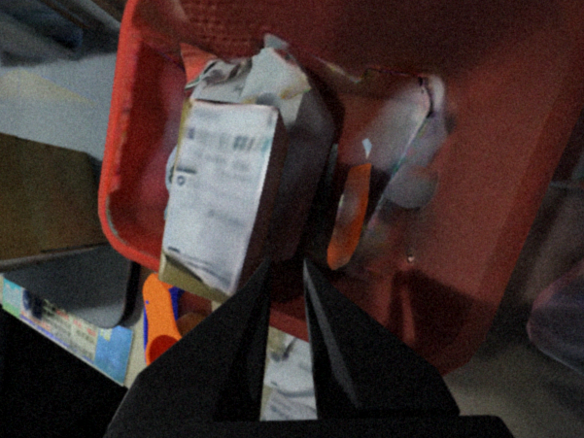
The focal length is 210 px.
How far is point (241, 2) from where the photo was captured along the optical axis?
0.637ft

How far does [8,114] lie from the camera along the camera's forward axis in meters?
0.39

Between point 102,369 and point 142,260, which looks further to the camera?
point 102,369

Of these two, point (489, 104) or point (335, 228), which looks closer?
point (489, 104)

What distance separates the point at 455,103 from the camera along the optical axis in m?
0.20

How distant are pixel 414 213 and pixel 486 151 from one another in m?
0.08

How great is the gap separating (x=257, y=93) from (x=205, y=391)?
21.6 cm

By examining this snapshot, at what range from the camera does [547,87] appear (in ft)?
0.42

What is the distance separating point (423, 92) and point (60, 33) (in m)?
0.50

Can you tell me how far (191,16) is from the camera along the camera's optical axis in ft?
0.74

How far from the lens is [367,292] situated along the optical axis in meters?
0.23

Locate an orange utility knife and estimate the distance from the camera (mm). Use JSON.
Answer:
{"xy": [350, 200], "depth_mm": 240}

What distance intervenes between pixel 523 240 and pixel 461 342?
80 millimetres

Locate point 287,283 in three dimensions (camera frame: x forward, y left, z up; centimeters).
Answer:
(22.2, 0.5, -6.9)

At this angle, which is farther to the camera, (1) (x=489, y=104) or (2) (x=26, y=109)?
(2) (x=26, y=109)

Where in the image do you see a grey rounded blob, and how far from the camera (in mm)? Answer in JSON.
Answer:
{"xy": [424, 181], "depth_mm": 202}

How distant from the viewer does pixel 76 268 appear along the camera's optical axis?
0.36m

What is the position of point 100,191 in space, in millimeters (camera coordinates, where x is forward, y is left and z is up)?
(239, 222, 32)

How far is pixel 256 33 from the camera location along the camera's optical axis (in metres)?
0.22

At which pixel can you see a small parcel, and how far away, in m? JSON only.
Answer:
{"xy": [206, 201], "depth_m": 0.148}
